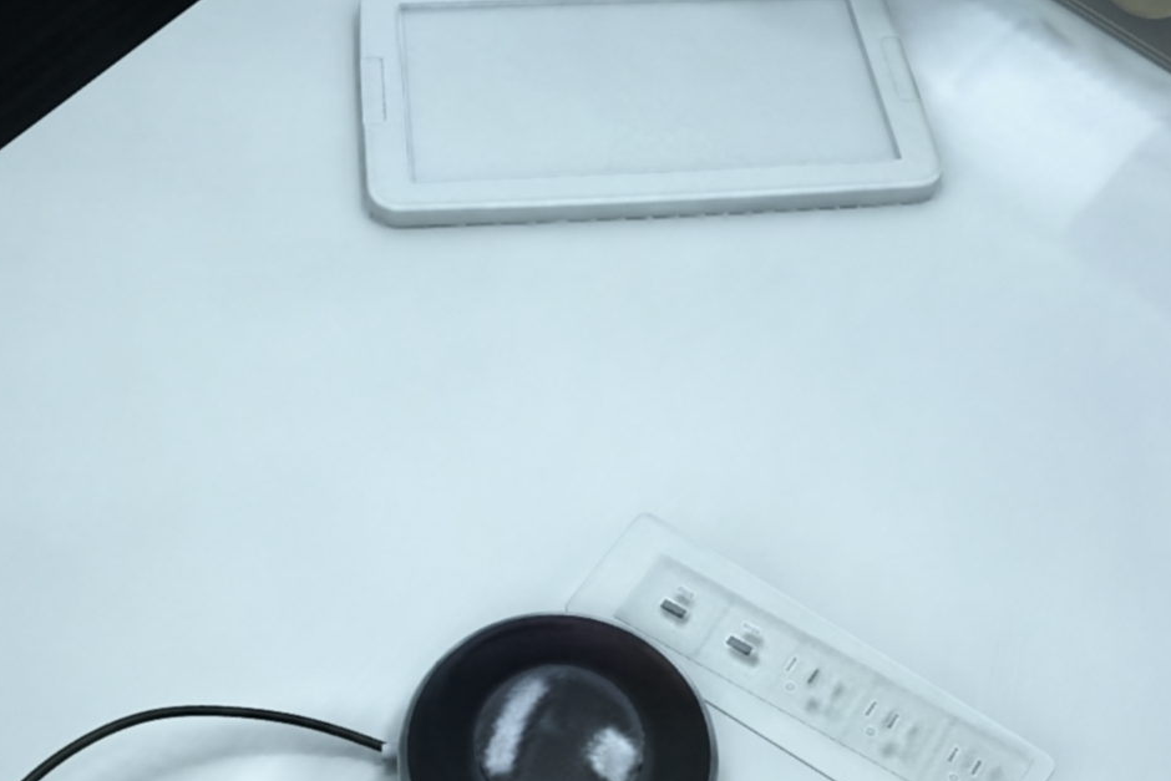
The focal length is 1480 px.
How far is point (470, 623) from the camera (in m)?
0.70
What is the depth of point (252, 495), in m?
0.74
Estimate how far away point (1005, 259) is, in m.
0.83
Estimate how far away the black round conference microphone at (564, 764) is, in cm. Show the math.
True size ≈ 13.6 cm
Edge pixels: (397, 764), (718, 764)
Apparent size = 718 − 397 = 321 px
Depth = focal length × true size ÷ apparent size = 1480 × 13.6 ÷ 321 = 62.7 cm
